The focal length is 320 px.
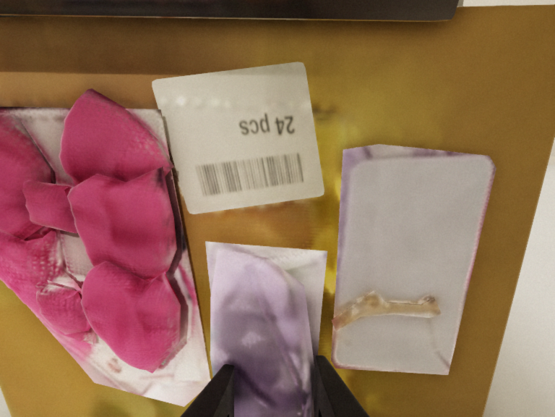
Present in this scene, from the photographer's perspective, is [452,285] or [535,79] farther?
[452,285]

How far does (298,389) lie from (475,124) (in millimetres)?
103

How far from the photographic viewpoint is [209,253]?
0.102 metres

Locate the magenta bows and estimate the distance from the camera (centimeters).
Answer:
[105,247], 10.4 centimeters

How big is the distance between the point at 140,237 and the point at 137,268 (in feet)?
0.044

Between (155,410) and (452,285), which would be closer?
(452,285)

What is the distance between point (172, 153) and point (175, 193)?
14 millimetres

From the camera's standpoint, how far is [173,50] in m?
0.100

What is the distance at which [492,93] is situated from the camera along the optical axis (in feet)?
0.335

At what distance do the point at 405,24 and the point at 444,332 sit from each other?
11.5 cm

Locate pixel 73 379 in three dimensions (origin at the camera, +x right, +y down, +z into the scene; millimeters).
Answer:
(-93, 78, 144)

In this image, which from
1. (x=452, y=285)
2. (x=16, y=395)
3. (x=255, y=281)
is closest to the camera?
(x=255, y=281)

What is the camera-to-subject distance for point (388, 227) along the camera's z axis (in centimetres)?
11.6

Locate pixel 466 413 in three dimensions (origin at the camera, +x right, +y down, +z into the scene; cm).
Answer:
(8.7, 9.4, 14.5)

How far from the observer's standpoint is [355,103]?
4.10 inches

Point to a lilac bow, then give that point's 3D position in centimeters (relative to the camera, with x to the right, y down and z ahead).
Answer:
(259, 331), at (-0.5, 3.7, 9.5)

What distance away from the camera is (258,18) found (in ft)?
0.271

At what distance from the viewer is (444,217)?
0.114m

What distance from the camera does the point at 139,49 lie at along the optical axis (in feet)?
0.330
